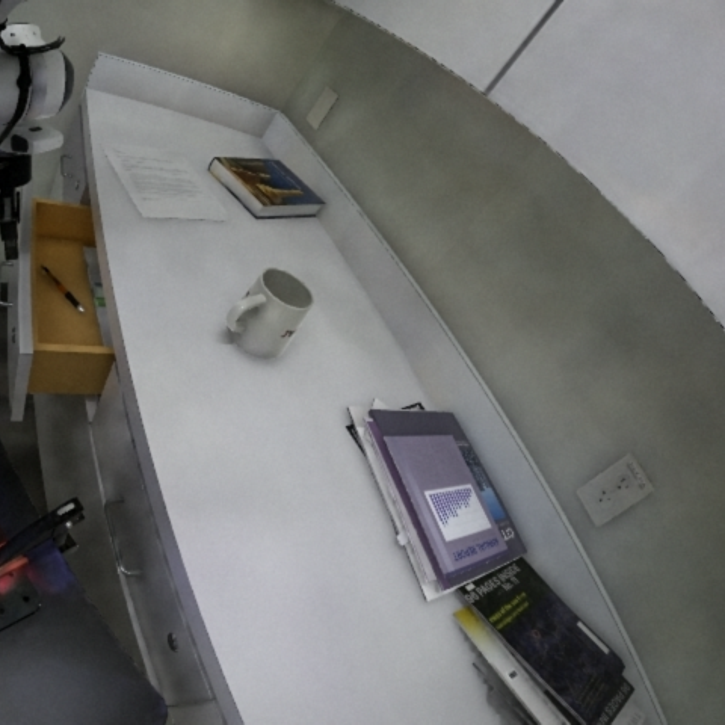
Prompt: Does the white mug fit in 0.12 m of space side to side?
Response: yep

Prompt: At what distance from the camera does the purple magazine at pixel (452, 502) appear?
Response: 0.693 m

Prompt: I'd like the distance from the camera to the white mug.
Response: 0.665 m

Prompt: The dark magazine at pixel (553, 624) and the white mug at pixel (266, 302): distance?
Response: 0.646 m

Prompt: The white mug length?
Response: 0.137 m

